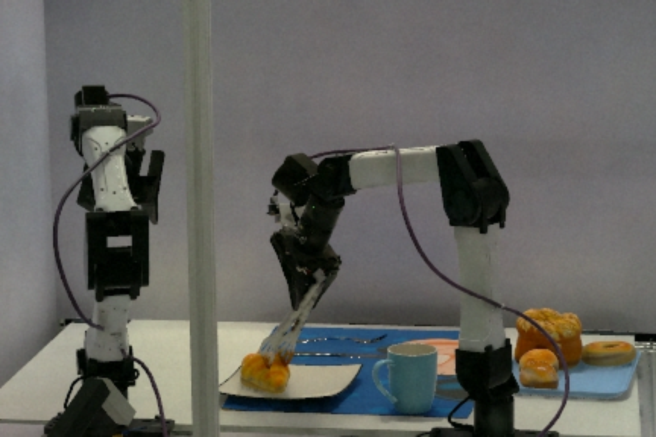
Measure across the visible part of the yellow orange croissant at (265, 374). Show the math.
Actual size ≈ 8.3 cm
Edges: (241, 374), (290, 374)
Apparent size = 290 − 241 = 49 px
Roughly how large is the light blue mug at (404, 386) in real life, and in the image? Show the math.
Actual size ≈ 12.2 cm
Edges: (404, 342), (404, 412)
Apparent size = 412 − 342 = 70 px
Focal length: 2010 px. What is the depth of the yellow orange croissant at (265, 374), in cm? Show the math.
Depth = focal length × actual size / apparent size = 2010 × 8.3 / 49 = 340.5 cm
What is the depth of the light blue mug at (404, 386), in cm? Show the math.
Depth = focal length × actual size / apparent size = 2010 × 12.2 / 70 = 350.3 cm
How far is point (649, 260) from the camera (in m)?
3.862
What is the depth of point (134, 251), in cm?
294.4
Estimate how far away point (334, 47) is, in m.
3.855
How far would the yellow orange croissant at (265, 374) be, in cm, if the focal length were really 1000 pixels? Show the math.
Depth = focal length × actual size / apparent size = 1000 × 8.3 / 49 = 169.4 cm
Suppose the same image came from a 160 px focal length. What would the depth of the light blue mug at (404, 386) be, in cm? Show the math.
Depth = focal length × actual size / apparent size = 160 × 12.2 / 70 = 27.9 cm
